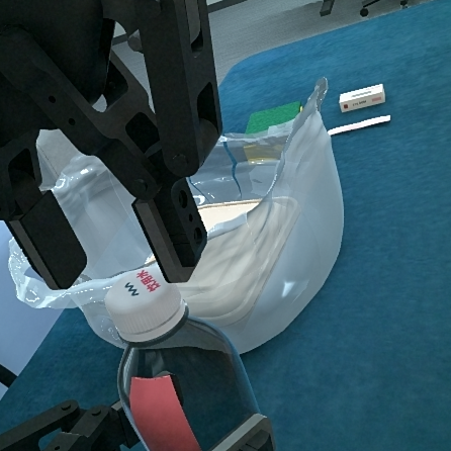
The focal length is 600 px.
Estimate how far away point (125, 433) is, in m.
0.292
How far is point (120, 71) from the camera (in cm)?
20.7
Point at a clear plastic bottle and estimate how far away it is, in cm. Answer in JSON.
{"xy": [197, 396], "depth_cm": 24.6}
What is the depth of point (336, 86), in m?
0.903
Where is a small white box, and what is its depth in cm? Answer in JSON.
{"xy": [370, 95], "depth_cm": 78.3}
